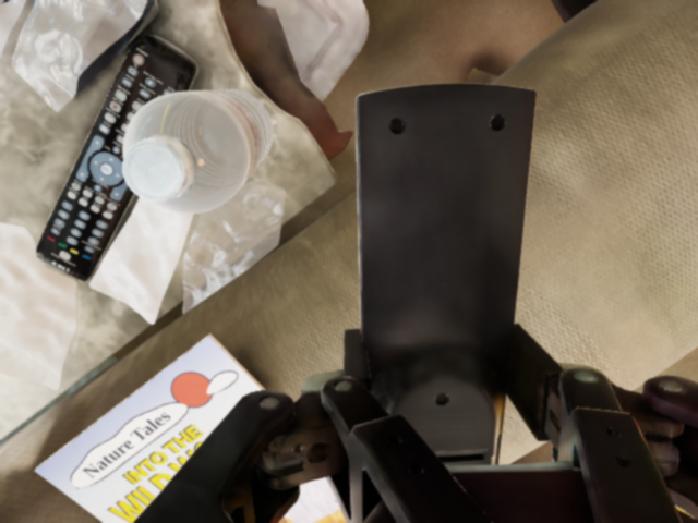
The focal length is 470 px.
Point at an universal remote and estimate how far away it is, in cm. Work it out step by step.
Pixel: (96, 182)
Edges: (58, 271), (172, 44)
Size in pixels = √((172 - 58)² + (271 - 44)²) = 254 px
Real size ≈ 20.7 cm
Depth = focal length · real size / size in pixels = 470 · 20.7 / 254 = 38.3 cm
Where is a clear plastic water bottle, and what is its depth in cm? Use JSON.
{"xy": [225, 155], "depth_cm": 23.0}
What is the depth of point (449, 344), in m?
0.15
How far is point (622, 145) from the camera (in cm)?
27.1
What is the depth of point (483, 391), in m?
0.15
